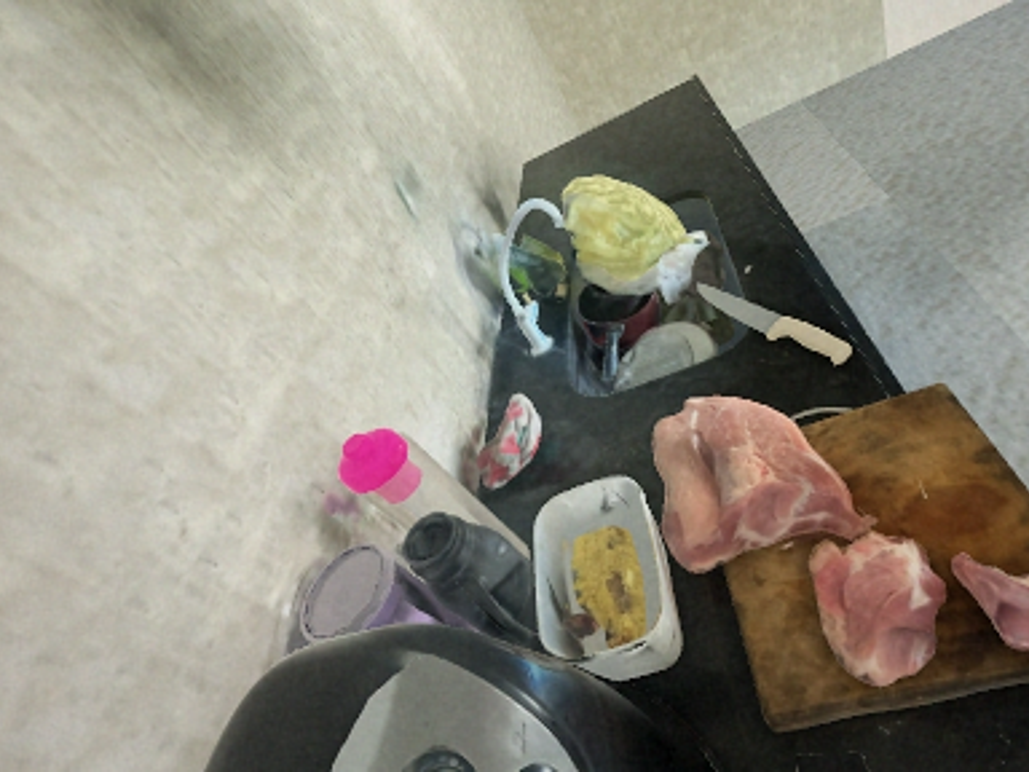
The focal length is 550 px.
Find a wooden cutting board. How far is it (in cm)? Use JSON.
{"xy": [882, 443], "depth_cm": 60.5}
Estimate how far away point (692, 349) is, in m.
1.028
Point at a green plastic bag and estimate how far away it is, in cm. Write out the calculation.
Pixel: (534, 269)
Edges: (517, 246), (557, 286)
Size in pixels = √((557 - 517)² + (286 - 246)²) = 57 px
Actual size ≈ 11.5 cm
Depth = focal length · actual size / size in pixels = 550 · 11.5 / 57 = 111.0 cm
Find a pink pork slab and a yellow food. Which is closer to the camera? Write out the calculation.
Pink pork slab: at (864, 591), depth ≈ 49.5 cm
Yellow food: at (604, 596), depth ≈ 57.2 cm
Compare the depths: 49.5 < 57.2
Answer: pink pork slab
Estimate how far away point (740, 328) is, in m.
1.084
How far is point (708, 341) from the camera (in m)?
0.977
